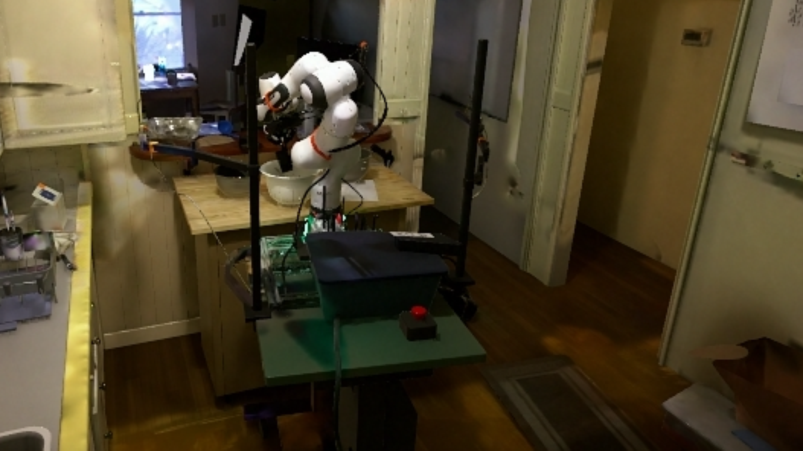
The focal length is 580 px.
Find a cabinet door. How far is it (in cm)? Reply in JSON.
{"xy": [76, 89], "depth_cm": 209.3}
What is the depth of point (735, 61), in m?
2.45
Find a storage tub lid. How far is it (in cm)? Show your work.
Position in the image: (342, 253)
Endpoints: (311, 259), (427, 254)
Apparent span = √((427 - 311)² + (259 - 254)²) = 116 px
Actual span ≈ 37.3 cm
Depth = focal length · actual span / apparent span = 580 · 37.3 / 116 = 186.5 cm
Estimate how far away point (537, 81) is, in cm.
361.9
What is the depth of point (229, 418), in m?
2.56
